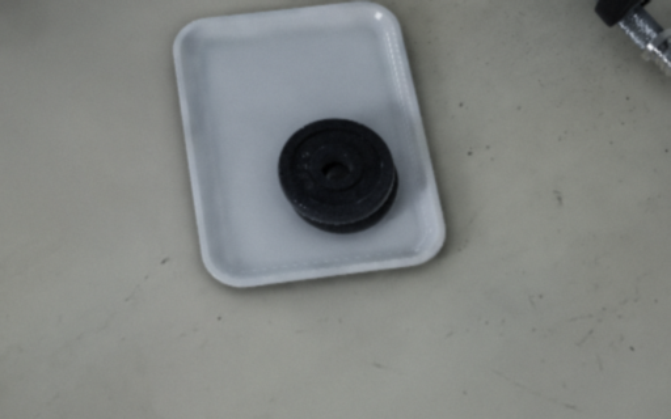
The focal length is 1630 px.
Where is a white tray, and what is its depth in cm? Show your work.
Location: (243, 240)
Opposite edges: (187, 158), (423, 126)
Apparent span = √((423 - 187)² + (158 - 126)²) = 238 px
Real span ≈ 19.9 cm
Depth = focal length · real span / apparent span = 1630 · 19.9 / 238 = 136.3 cm
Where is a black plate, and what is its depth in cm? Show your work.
Location: (347, 147)
Opposite edges: (277, 170), (394, 170)
Apparent span = 394 - 277 = 117 px
Real span ≈ 9.5 cm
Depth = focal length · real span / apparent span = 1630 · 9.5 / 117 = 132.4 cm
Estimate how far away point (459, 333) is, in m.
1.29
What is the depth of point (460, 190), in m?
1.36
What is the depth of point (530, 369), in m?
1.28
